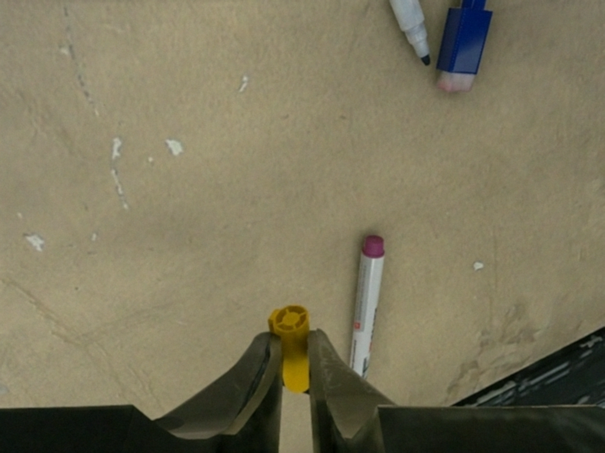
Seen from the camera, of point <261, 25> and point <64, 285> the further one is point <64, 285>.
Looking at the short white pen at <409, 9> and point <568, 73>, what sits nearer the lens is the short white pen at <409, 9>.
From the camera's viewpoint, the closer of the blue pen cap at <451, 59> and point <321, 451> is point <321, 451>.
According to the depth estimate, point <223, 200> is 186 millimetres from the camera.
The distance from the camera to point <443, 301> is 237 millimetres.
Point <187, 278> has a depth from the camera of 200 millimetres.
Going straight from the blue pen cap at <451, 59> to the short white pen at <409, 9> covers 25 millimetres.
